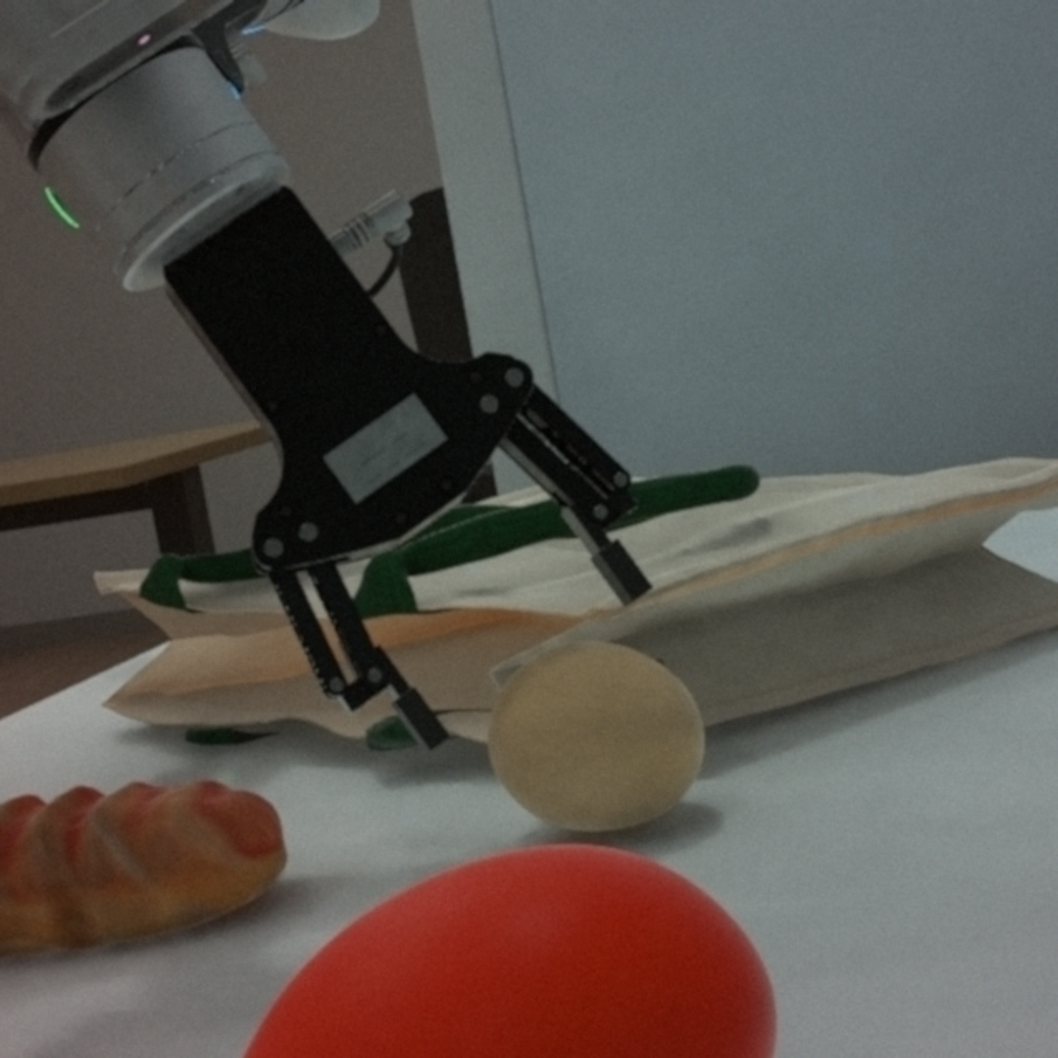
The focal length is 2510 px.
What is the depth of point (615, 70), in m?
1.397
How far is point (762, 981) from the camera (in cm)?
38.0
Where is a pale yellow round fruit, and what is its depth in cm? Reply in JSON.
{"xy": [577, 724], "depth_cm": 65.0}
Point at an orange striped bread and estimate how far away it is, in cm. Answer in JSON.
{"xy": [86, 863], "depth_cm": 64.4}
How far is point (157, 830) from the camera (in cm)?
64.8
